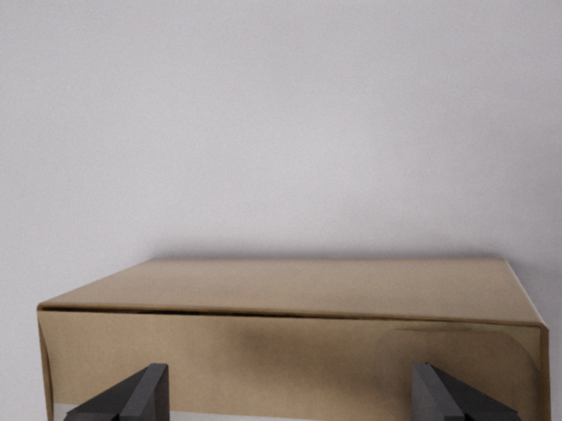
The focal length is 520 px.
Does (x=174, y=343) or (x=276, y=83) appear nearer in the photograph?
(x=174, y=343)

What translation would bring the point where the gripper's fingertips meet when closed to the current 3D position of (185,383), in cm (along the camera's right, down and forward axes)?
(-4.6, 1.1, 3.0)

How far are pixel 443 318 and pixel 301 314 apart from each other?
55mm

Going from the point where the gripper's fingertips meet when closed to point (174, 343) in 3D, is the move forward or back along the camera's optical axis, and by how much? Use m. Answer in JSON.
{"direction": "forward", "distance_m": 0.027}

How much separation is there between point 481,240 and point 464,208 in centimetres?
2.0

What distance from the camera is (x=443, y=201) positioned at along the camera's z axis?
289 millimetres

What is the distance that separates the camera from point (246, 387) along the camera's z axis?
0.735ft

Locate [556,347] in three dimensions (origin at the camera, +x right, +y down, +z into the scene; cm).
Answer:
(14.9, 7.4, 28.1)

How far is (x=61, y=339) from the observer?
0.25 metres

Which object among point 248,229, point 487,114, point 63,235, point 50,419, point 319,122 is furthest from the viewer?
point 63,235

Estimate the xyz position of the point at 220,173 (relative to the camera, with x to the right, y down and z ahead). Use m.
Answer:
(-0.038, -0.023, 0.324)

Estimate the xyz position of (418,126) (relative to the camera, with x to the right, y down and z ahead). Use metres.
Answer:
(0.076, -0.046, 0.288)

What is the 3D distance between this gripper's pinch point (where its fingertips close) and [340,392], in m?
0.03

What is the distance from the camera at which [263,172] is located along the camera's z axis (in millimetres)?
316

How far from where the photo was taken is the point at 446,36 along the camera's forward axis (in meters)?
0.28

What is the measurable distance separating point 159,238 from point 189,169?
0.05m

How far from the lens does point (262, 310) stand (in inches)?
8.46

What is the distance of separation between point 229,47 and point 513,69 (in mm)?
160

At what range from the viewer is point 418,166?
29.0cm

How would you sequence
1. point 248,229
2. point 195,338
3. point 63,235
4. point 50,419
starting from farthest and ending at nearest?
1. point 63,235
2. point 248,229
3. point 50,419
4. point 195,338

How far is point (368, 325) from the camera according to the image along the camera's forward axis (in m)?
0.20

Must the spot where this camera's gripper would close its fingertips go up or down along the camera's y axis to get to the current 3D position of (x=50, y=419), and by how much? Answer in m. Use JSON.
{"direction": "down", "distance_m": 0.036}

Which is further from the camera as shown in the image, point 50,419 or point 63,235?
point 63,235

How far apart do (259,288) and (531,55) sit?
183 millimetres

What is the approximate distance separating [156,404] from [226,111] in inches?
7.64

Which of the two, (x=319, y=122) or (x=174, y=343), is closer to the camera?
(x=174, y=343)

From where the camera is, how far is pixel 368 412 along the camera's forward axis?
0.688ft
